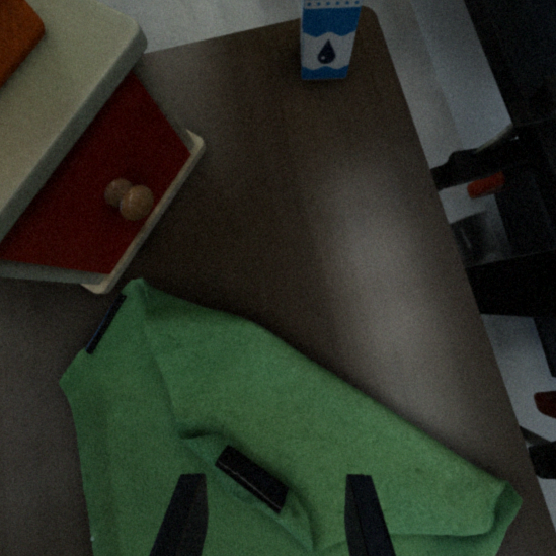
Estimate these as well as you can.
Q: Is the blue white milk carton at (337, 11) found on the right side of the jaws from the camera's view? Write 1 for yes and 0 for no.
A: 1
Q: Is the spot at (249, 392) found on the right side of the jaws from the camera's view? Write 1 for yes and 0 for no.
A: 0
Q: Is the spot at (295, 68) found on the right side of the jaws from the camera's view? Write 1 for yes and 0 for no.
A: 1
Q: From the tips of the fingers, how far forward along the approach axis is the blue white milk carton at (337, 11)? No need to be exact. Spell it out.
A: thirteen centimetres
Q: Robot, how far up or down in your own frame do you need to shift to line up with the blue white milk carton at (337, 11)? No need to be exact. Spell it out.
A: up by twenty-two centimetres
Q: Homework: in the wrist camera image, how far above or below the gripper axis is the spot at (295, 68)? No need to be exact. Spell it out.
A: up by twenty-one centimetres
